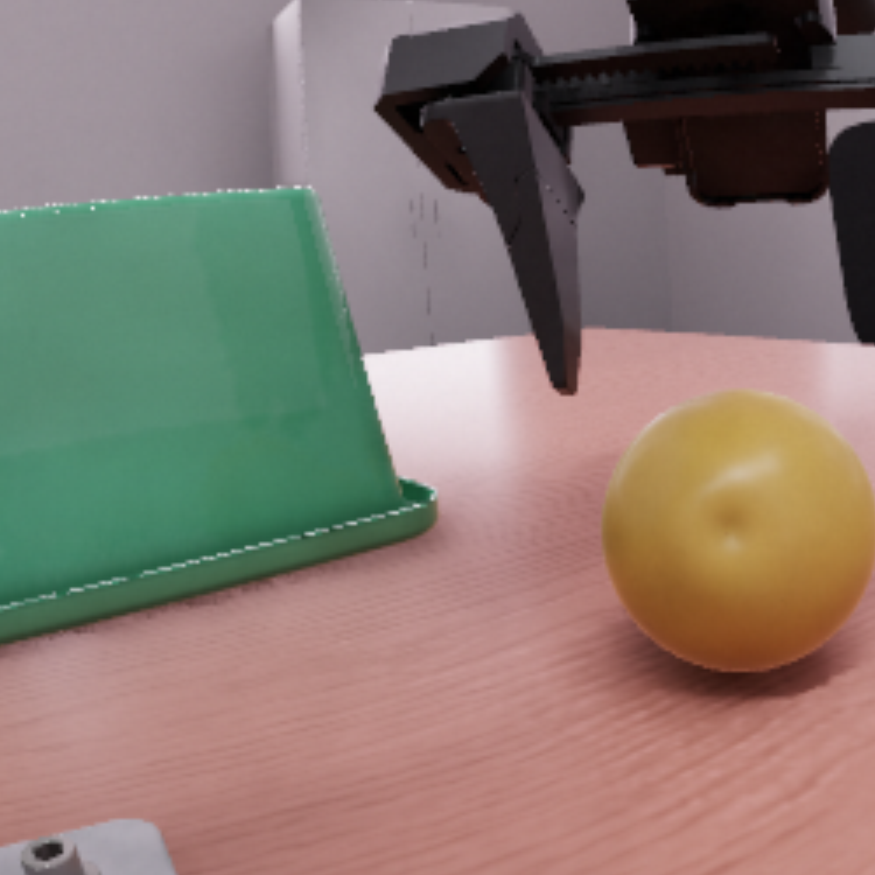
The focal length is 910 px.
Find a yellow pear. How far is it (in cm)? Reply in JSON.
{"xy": [771, 516], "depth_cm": 17.1}
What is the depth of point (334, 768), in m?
0.171
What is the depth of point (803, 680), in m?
0.196
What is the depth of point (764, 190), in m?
0.296
